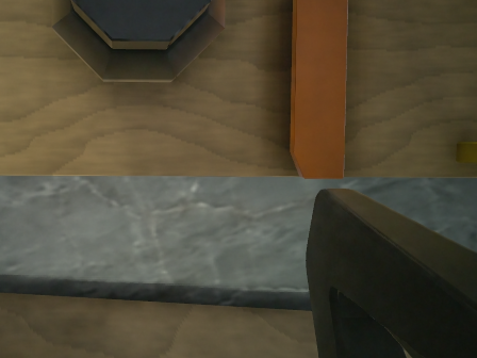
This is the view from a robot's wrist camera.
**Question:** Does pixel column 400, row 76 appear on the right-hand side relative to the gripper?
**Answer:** Yes

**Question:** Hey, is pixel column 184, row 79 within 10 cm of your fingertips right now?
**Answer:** Yes

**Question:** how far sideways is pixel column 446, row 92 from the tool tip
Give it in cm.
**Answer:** right: 5.8

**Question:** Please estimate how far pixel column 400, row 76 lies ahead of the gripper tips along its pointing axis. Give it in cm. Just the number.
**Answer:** 4.8

